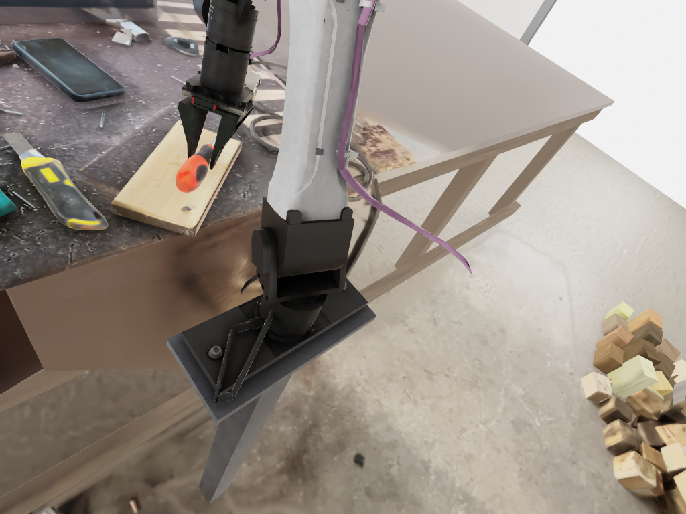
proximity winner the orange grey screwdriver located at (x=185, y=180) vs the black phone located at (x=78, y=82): the orange grey screwdriver
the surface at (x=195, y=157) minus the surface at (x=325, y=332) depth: 6.8 centimeters
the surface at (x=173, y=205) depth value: 50.4 centimeters
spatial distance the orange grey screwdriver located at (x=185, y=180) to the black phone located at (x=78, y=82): 30.4 centimeters
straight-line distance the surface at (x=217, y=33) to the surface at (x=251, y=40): 4.3 centimeters
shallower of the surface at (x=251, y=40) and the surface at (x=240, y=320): the surface at (x=240, y=320)
